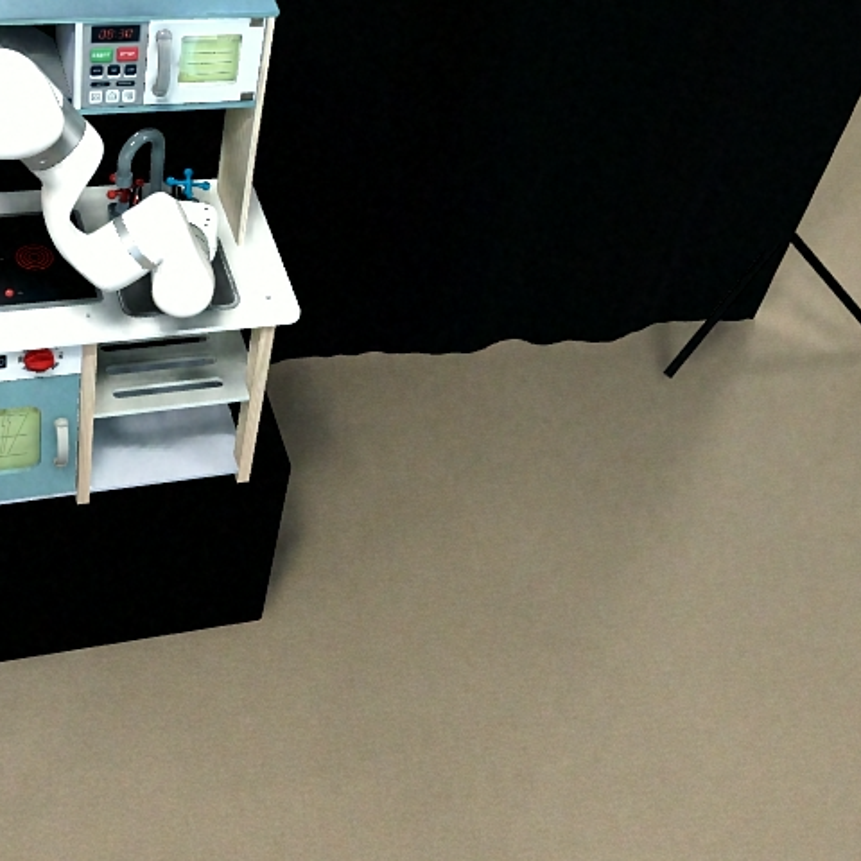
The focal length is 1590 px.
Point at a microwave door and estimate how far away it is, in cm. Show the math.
Pixel: (203, 54)
Edges: (145, 62), (259, 59)
Apparent span = √((259 - 145)² + (62 - 59)²) = 114 px
Real span ≈ 14.4 cm
Depth = focal length × real span / apparent span = 1590 × 14.4 / 114 = 200.8 cm
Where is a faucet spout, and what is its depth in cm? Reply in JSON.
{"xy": [158, 155], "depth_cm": 214.6}
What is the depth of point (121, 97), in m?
1.978
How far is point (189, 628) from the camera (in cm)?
273.3
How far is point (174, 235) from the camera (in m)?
1.899
